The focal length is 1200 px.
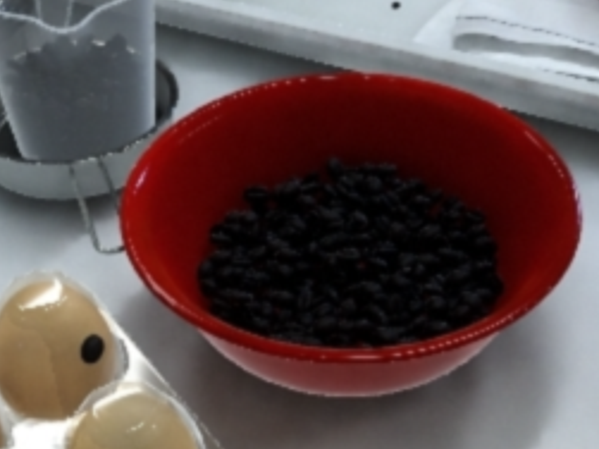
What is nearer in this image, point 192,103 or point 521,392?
point 521,392

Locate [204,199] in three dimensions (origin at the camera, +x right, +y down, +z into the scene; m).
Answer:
(-0.038, -0.010, 0.478)

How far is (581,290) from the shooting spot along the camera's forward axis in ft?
1.559

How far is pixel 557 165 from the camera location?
44.7cm

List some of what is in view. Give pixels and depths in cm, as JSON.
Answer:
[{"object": "red bowl", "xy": [359, 127], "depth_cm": 49.9}, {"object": "translucent plastic cup", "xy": [63, 51], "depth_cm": 48.4}]

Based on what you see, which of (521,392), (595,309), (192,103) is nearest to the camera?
(521,392)

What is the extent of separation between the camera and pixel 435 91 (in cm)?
48.8

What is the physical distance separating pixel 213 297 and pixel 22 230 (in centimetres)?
11.0

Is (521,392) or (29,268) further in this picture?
(29,268)

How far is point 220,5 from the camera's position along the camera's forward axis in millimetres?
593

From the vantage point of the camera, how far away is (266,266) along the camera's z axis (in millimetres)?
462

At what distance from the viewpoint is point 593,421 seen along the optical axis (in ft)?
1.387

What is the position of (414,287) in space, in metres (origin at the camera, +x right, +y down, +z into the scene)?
(0.043, 0.024, 0.450)

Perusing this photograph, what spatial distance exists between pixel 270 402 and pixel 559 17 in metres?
0.265

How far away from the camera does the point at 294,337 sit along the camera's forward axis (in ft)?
1.415

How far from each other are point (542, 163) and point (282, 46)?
19.5 cm

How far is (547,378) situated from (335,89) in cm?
14.6

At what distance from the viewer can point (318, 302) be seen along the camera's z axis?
17.57 inches
